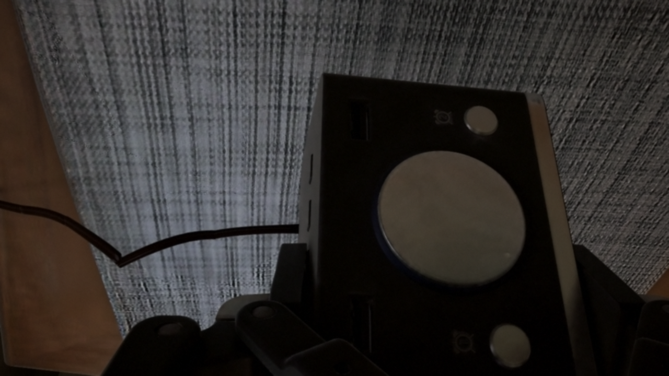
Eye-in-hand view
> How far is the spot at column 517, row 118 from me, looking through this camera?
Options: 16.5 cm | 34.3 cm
16.5 cm
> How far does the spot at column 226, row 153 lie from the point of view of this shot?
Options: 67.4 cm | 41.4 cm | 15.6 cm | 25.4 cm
25.4 cm
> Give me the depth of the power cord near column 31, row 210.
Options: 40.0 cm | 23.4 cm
23.4 cm
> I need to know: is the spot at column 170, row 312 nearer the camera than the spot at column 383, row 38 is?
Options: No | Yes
No
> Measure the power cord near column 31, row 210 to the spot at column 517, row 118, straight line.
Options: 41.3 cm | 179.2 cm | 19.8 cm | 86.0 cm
19.8 cm
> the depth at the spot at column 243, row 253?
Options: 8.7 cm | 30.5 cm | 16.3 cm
30.5 cm
